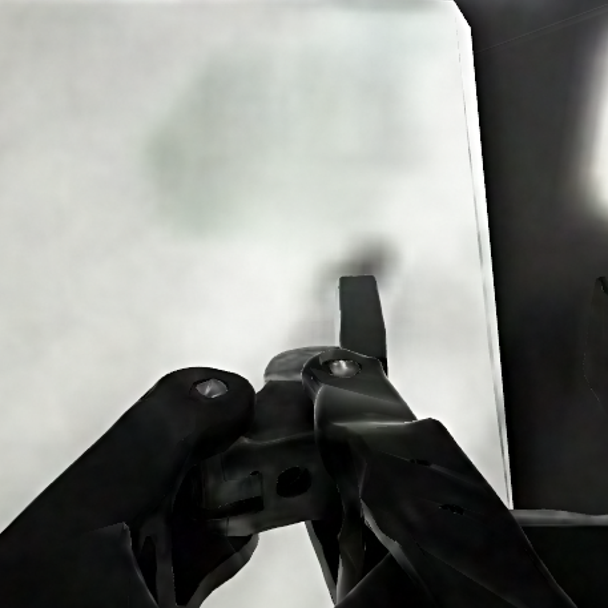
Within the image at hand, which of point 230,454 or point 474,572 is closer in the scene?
point 474,572

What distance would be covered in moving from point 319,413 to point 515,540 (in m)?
0.032

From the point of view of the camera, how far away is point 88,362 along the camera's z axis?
194 mm

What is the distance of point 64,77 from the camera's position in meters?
0.192

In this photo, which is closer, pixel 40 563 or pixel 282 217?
pixel 40 563

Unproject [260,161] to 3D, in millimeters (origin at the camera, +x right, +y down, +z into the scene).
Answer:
(-10, -31, 187)

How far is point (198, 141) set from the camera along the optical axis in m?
0.188

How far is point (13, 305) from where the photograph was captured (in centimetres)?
19.6

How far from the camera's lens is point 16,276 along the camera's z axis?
0.195 metres

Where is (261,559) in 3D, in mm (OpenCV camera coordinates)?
(-9, 56, 193)

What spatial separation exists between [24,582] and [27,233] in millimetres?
122

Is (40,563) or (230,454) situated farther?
(230,454)

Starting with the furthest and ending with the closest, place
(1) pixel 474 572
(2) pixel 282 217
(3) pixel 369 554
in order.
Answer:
1. (2) pixel 282 217
2. (3) pixel 369 554
3. (1) pixel 474 572

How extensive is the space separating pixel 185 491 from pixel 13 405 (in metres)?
0.087

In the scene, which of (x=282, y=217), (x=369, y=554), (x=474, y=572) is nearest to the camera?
(x=474, y=572)

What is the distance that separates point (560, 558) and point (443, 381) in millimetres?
92

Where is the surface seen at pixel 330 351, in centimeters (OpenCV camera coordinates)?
(0.4, 0.7, 12.8)

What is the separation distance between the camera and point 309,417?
0.125 metres

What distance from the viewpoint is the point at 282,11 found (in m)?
0.186

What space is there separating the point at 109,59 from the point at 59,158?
0.99 inches

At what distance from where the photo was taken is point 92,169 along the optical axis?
0.192 meters

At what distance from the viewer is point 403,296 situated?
0.183 m

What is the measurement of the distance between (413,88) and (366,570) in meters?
0.111
